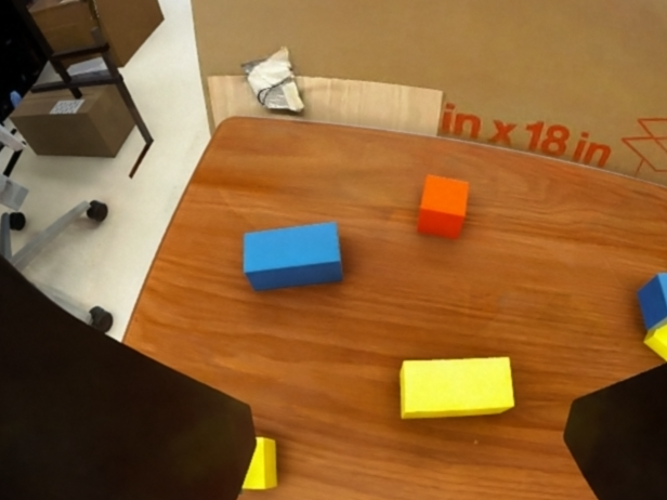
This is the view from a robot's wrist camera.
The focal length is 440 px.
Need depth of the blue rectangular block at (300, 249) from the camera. 264 millimeters
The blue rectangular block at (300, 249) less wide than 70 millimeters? Yep
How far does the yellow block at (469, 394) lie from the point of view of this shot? 224 millimeters
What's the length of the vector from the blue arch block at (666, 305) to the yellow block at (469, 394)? 140 millimeters
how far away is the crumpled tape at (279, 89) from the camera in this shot 353 millimeters
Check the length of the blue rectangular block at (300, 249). 60 millimeters
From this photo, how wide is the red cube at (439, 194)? 29 millimeters
